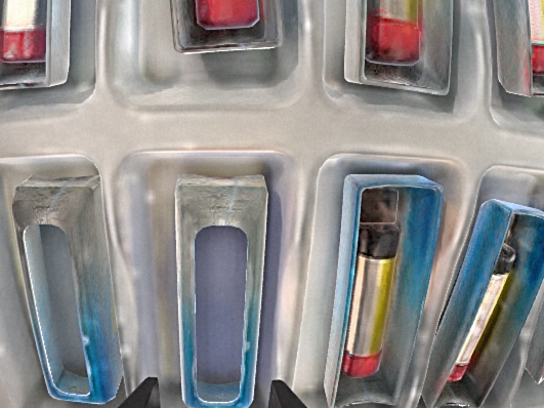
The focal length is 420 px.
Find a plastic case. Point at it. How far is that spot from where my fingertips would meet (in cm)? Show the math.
Where the fingertips would meet: pixel (214, 394), depth ≈ 11.3 cm
Plastic case: pixel (191, 198), depth ≈ 10.8 cm
Ahead = object depth - fingertip depth = 10.8 - 11.3 = -0.5 cm
Right of the fingertips ≈ -0.6 cm
Down from the fingertips ≈ -5.5 cm
Distance = sqrt(ahead^2 + right^2 + down^2) = sqrt((-0.5)^2 + (-0.6)^2 + (-5.5)^2) = 5.6 cm
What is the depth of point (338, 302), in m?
0.124
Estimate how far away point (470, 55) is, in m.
0.093
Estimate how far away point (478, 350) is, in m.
0.139
